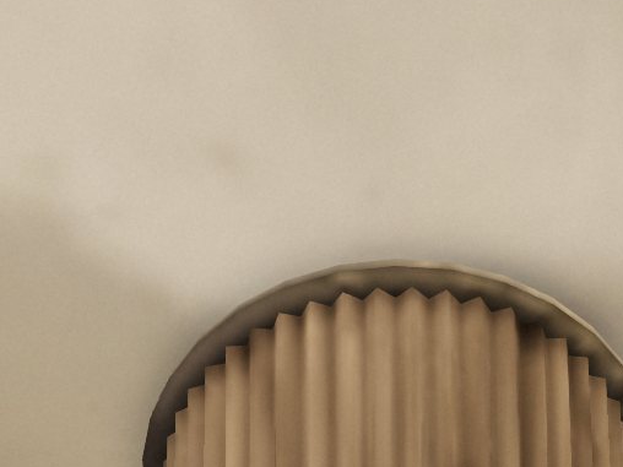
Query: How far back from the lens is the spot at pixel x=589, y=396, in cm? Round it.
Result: 12 cm.
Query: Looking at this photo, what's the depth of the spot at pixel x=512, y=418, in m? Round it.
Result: 0.10 m.
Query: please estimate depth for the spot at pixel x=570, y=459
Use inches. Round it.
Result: 4 in.
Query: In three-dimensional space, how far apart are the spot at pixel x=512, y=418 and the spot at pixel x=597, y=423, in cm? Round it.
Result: 2 cm.
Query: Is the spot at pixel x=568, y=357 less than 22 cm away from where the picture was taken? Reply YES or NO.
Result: YES.
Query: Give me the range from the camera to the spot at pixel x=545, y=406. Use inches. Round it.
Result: 4 in.
